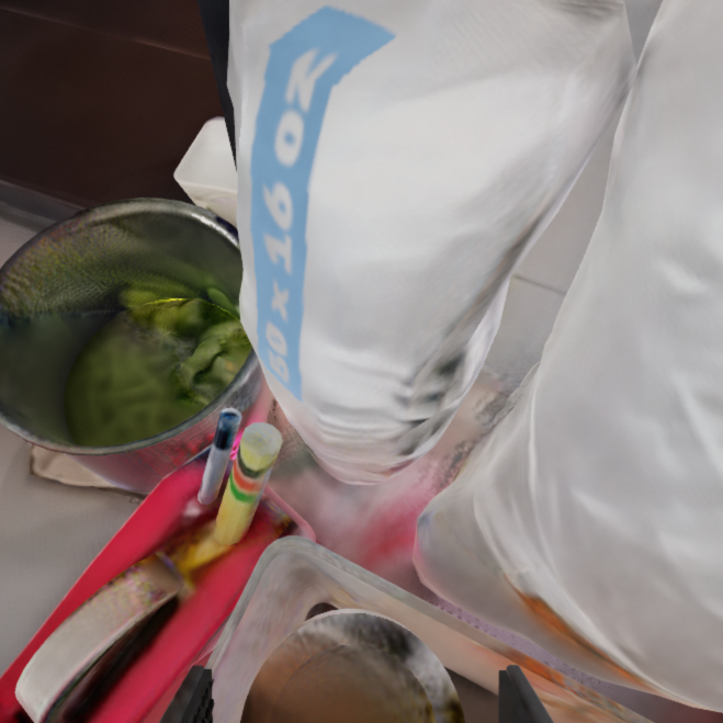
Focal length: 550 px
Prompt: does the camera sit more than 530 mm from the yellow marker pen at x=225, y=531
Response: nope

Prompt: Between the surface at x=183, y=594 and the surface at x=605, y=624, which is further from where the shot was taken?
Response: the surface at x=183, y=594

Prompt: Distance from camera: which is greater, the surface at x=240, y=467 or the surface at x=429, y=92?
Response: the surface at x=240, y=467

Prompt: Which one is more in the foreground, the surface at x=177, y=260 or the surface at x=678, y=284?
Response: the surface at x=678, y=284

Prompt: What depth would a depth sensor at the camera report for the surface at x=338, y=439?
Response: 227 mm

